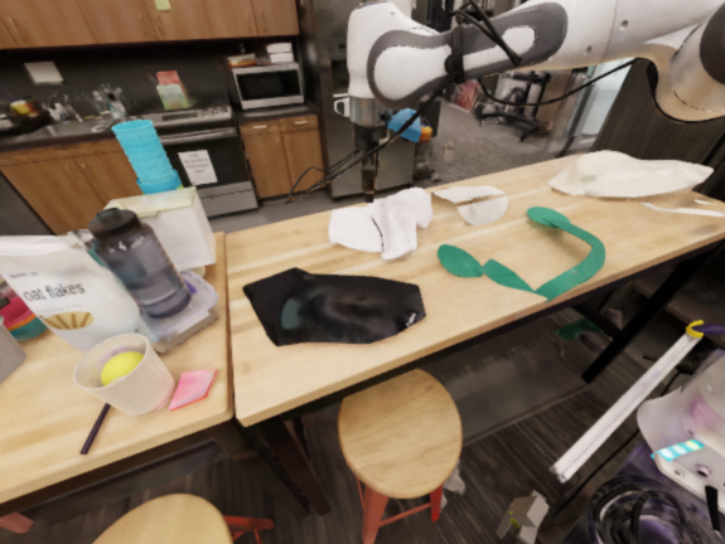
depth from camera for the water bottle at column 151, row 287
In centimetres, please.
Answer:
The water bottle at column 151, row 287 sits about 54.1 cm away.
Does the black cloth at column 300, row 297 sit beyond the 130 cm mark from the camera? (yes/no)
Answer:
No
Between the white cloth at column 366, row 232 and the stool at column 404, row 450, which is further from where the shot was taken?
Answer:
The farther one is the white cloth.
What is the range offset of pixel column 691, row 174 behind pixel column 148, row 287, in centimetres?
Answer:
That's about 41.8 cm.
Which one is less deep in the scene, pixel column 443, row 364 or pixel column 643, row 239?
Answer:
That would be pixel column 643, row 239.
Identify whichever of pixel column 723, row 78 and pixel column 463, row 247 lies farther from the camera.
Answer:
Farther: pixel column 463, row 247
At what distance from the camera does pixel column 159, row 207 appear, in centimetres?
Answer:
I'd estimate 61.8 cm.
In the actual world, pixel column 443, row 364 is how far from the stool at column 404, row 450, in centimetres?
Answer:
I get 99.9 cm.
